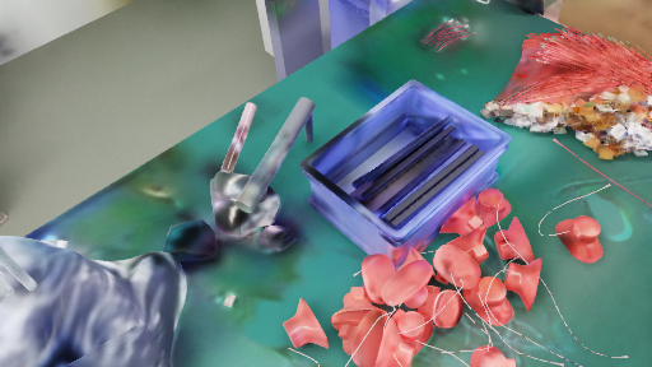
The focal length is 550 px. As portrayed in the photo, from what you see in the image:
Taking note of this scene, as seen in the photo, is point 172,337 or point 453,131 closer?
point 172,337

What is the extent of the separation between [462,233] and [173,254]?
0.472 metres

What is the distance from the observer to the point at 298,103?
0.973 meters

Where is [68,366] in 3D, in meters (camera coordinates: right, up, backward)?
(-0.324, -0.230, -0.691)

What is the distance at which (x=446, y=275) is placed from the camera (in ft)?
2.699

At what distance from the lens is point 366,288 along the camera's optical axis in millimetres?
821

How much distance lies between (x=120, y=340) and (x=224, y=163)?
32.3 centimetres

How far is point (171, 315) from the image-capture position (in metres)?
0.826

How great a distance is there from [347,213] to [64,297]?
0.424 metres

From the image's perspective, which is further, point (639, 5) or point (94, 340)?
point (639, 5)

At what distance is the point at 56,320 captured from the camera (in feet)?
2.289

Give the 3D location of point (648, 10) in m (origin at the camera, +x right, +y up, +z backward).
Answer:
(0.643, 0.344, -1.095)

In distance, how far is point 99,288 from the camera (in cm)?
74.8

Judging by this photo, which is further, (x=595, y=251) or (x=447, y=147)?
(x=447, y=147)

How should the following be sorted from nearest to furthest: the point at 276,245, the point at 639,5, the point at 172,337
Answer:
the point at 172,337 → the point at 276,245 → the point at 639,5

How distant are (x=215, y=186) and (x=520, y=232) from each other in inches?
19.68

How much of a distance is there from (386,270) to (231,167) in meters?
0.308

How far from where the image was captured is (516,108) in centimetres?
105.1

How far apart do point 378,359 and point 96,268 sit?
41.1 centimetres

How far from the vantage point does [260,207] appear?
93.1 cm

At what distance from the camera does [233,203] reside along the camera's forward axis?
36.29 inches

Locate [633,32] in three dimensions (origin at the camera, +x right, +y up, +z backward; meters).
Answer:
(0.640, 0.314, -1.145)

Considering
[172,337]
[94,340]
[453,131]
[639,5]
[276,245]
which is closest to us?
[94,340]
